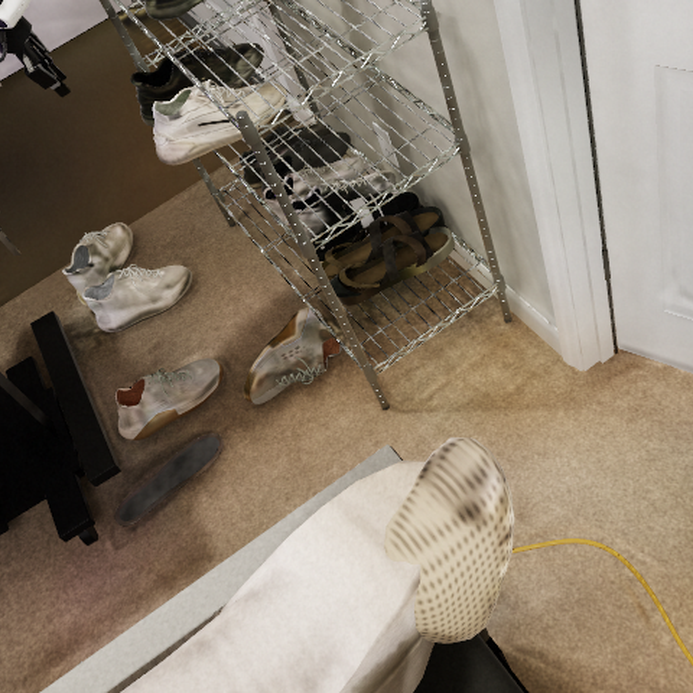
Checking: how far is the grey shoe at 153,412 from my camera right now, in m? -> 2.23 m
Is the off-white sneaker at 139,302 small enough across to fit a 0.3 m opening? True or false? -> true
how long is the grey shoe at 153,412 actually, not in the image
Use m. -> 0.28 m
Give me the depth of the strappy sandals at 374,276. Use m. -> 2.16 m
